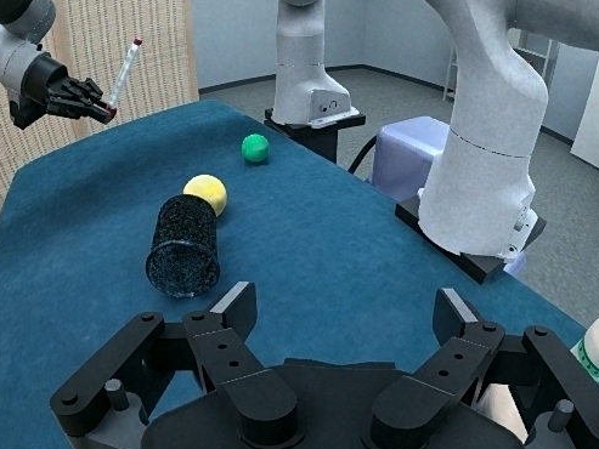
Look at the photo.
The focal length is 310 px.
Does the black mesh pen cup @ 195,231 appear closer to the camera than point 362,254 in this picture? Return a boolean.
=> true
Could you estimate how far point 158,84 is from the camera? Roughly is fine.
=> about 47 inches
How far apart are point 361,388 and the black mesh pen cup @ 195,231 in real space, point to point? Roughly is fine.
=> about 11 inches
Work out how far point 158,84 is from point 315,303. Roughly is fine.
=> about 50 inches
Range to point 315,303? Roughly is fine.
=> about 13 inches
